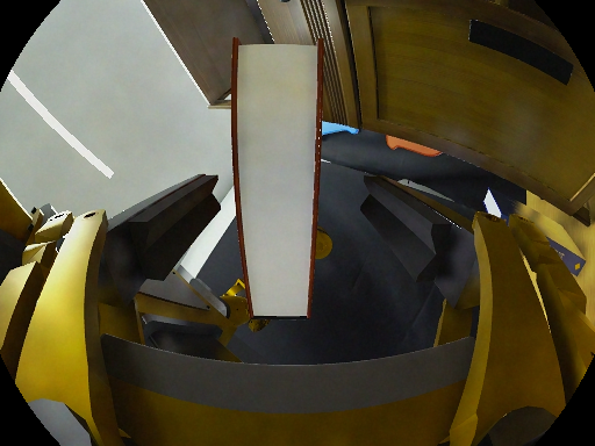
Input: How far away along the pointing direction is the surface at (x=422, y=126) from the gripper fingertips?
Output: Close to 8.9 in.
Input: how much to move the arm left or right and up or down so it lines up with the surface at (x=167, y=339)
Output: Approximately 6.1 in to the left and 7.2 in down.
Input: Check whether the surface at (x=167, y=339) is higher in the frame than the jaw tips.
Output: No.
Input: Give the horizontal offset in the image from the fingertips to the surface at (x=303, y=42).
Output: Maybe 0.8 in to the right.
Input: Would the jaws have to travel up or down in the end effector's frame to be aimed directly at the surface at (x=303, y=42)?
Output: In the gripper's frame, pointing straight at the surface at (x=303, y=42) requires the gripper to move up.
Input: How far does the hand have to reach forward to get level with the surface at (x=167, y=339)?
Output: The surface at (x=167, y=339): 0.8 in.
